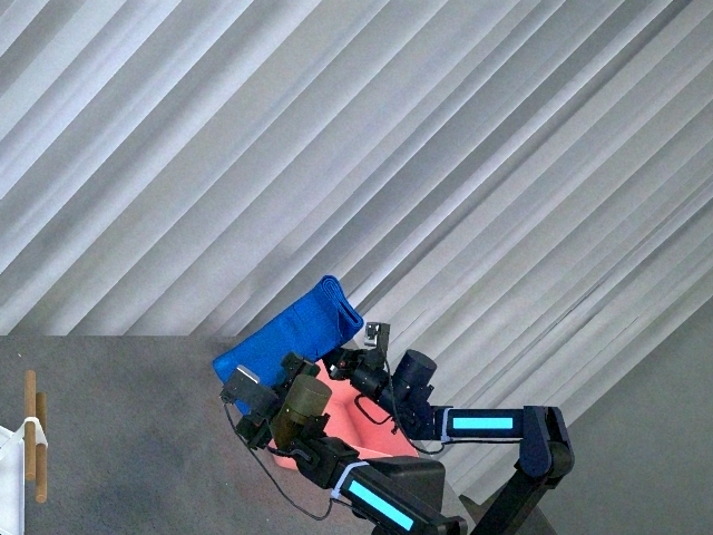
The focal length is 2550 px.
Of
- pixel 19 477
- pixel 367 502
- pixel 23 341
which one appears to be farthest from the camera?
pixel 23 341

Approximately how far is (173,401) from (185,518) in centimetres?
29.7

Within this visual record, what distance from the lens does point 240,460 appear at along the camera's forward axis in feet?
15.143

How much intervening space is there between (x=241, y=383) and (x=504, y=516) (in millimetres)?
583

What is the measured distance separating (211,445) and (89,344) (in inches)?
11.19

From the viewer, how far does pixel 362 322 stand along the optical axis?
4.392m

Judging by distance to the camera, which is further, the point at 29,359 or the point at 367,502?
the point at 29,359

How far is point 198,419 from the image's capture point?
461.4 cm

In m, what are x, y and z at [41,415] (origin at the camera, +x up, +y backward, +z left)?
(-0.236, -4.080, 0.503)

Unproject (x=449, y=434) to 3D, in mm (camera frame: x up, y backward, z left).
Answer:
(-282, -4331, -158)

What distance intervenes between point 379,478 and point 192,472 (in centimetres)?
75.1

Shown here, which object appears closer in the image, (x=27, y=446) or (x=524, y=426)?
(x=27, y=446)

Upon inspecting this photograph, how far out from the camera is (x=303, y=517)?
15.203ft

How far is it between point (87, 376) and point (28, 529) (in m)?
0.477

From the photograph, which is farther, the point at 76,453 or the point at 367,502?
the point at 76,453

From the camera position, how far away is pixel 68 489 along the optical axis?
164.92 inches

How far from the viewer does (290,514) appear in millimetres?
4610

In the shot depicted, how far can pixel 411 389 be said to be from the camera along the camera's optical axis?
4.390 meters

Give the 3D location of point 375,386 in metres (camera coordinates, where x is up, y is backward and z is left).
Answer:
(-0.205, -4.416, -0.034)

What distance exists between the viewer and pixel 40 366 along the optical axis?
172.37 inches

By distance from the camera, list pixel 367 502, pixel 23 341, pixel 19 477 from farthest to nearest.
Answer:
pixel 23 341 → pixel 19 477 → pixel 367 502

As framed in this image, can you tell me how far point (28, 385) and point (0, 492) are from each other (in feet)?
0.574

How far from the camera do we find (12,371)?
430.9 centimetres
